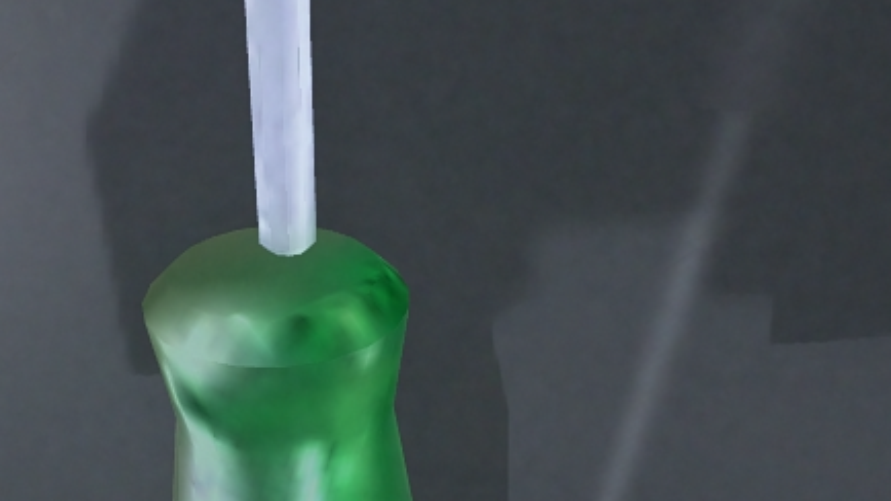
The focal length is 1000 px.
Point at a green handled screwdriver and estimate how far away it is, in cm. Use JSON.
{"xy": [267, 335], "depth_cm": 9.1}
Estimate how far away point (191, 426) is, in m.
0.10
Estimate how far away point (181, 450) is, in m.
0.11
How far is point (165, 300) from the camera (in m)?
0.10
